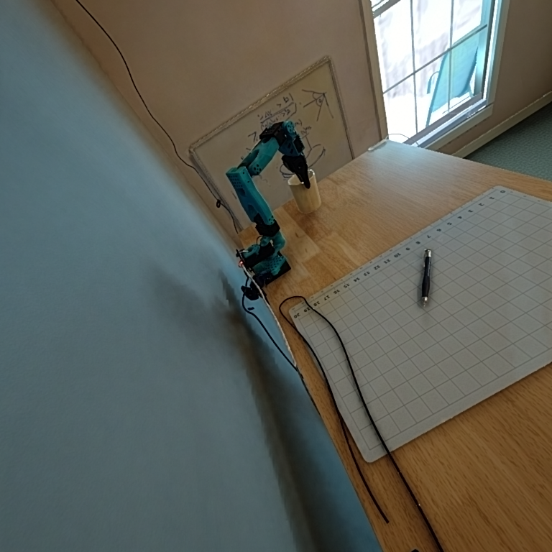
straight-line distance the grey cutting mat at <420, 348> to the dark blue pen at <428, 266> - 16.6 centimeters
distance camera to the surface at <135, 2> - 94.4 centimeters
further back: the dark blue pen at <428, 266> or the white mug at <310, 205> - The white mug
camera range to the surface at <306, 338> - 49.8 centimeters
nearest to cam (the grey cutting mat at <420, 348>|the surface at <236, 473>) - The surface at <236, 473>
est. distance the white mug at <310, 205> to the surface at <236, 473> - 63.0 centimeters
